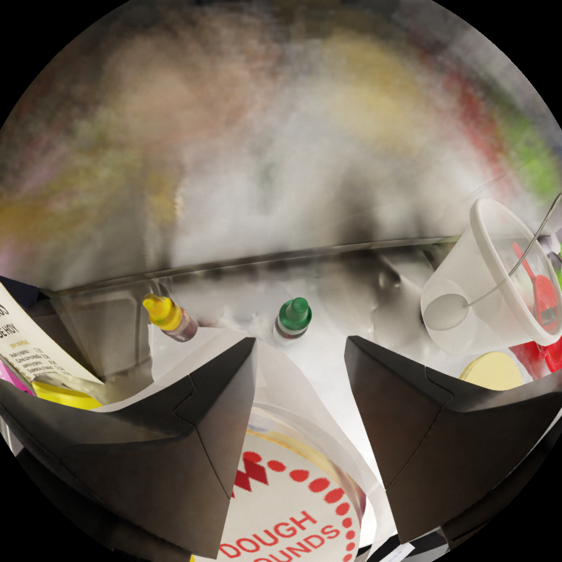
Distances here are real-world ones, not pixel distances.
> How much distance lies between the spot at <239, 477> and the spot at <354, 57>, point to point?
16.3 cm
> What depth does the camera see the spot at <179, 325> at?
13.9 cm
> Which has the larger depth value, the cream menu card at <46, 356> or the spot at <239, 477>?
The cream menu card at <46, 356>
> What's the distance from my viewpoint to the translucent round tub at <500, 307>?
8.4 cm
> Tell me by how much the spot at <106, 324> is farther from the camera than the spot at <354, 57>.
13.1 cm
